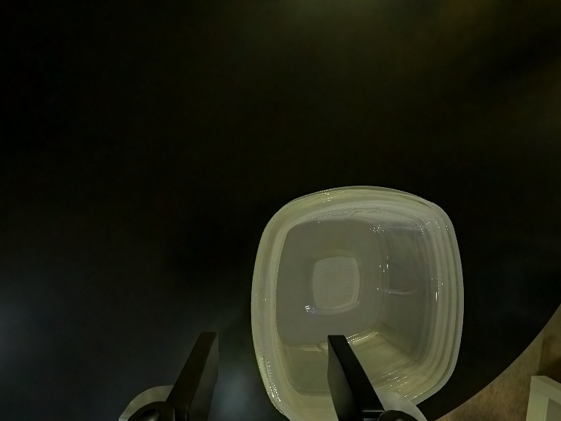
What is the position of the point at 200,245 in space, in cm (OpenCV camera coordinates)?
(-7.4, 3.0, 19.0)

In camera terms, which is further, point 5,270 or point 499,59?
point 499,59

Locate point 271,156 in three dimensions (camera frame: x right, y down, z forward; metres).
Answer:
(-0.011, -0.053, 0.209)

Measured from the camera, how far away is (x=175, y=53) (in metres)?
0.181

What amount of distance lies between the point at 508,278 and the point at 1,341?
21.37 inches

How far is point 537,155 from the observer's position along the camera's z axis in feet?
1.090

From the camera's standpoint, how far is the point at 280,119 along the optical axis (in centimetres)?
21.1

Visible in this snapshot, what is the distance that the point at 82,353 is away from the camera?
0.163m

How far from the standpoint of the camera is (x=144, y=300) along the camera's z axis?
17.7cm

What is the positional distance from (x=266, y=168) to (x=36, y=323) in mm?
218

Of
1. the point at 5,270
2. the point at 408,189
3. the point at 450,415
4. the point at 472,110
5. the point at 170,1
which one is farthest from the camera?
the point at 450,415

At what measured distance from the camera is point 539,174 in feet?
1.095

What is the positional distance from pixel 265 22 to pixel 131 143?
0.168 meters

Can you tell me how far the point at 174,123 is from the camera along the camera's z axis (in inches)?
7.15

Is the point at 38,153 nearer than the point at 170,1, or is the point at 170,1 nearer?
the point at 38,153

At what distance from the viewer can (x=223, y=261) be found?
0.196 meters

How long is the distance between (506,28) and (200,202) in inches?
18.09
